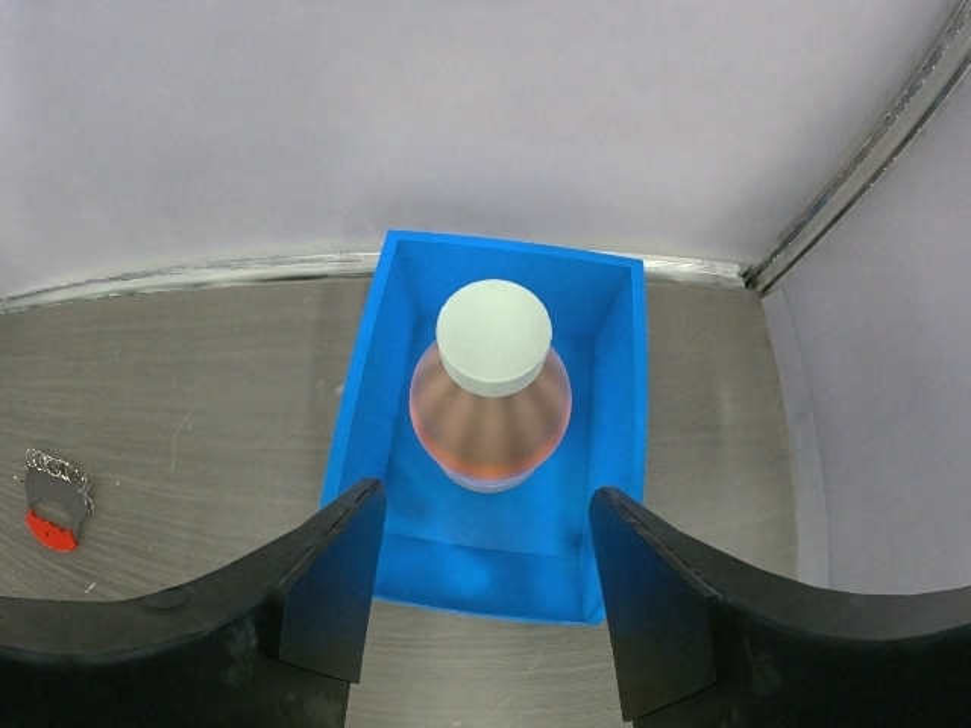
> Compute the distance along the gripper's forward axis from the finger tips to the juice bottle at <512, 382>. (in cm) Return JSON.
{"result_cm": 3.0}
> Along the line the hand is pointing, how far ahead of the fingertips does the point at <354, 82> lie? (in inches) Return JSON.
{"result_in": 9.0}
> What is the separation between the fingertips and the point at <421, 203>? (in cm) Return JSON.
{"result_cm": 29.3}
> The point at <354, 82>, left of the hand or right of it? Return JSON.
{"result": "left"}
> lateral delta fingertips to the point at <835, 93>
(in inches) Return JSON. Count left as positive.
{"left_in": -9.8}
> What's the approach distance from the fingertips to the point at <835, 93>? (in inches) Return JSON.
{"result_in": 8.3}
